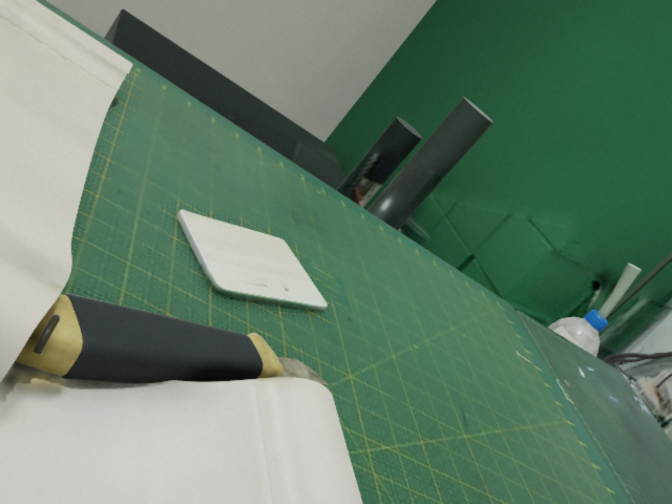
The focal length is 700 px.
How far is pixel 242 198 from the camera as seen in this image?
21.00 inches

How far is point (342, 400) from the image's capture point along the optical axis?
15.85 inches

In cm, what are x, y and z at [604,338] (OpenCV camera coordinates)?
(49.4, 15.9, 127.9)

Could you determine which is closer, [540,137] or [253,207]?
[253,207]

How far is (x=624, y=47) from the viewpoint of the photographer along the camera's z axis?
1.599 meters

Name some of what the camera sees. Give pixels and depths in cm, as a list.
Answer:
- white rectangular slab (218, 256): 42.5 cm

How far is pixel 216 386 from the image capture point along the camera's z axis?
0.304 m

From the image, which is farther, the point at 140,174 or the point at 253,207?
the point at 253,207

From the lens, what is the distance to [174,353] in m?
0.297

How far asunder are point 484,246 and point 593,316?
1.736 feet

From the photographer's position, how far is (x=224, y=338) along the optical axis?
33.0 centimetres

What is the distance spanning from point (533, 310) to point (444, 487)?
1.104m

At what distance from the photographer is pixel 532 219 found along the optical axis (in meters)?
1.578

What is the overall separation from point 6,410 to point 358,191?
102.8cm

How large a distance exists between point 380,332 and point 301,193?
0.178 meters

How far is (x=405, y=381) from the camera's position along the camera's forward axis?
1.564 ft

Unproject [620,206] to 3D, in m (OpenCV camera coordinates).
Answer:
(0.569, -0.092, 1.393)

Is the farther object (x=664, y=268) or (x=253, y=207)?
(x=664, y=268)
